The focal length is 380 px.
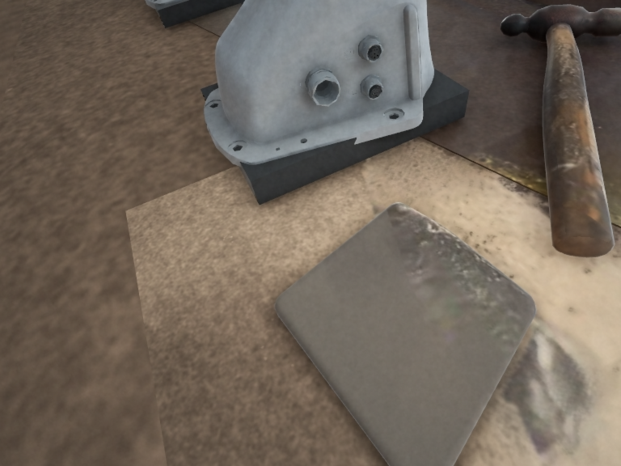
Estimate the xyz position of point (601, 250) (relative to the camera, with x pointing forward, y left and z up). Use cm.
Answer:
(22.6, -17.5, -1.0)

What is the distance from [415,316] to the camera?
0.707ft

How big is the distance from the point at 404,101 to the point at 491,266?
0.16 meters

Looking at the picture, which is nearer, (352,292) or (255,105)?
(352,292)

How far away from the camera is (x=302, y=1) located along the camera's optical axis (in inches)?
10.24

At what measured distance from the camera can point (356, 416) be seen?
0.622ft

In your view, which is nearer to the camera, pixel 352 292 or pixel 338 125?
pixel 352 292

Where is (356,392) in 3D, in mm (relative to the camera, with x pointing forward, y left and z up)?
(194, -24, -82)

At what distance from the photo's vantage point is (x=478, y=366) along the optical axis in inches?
7.59

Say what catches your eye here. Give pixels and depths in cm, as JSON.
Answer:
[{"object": "grey square slab", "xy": [458, 327], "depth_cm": 20.8}, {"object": "hammer", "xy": [567, 193], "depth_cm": 24.5}]

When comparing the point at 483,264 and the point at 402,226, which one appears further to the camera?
the point at 402,226

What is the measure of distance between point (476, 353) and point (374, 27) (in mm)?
225

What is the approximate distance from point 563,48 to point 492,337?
0.985ft

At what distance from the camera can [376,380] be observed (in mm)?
196

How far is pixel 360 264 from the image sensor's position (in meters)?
0.24

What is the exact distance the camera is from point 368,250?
25.0cm

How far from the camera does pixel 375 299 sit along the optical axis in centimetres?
22.6

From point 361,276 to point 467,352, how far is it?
7.4 cm
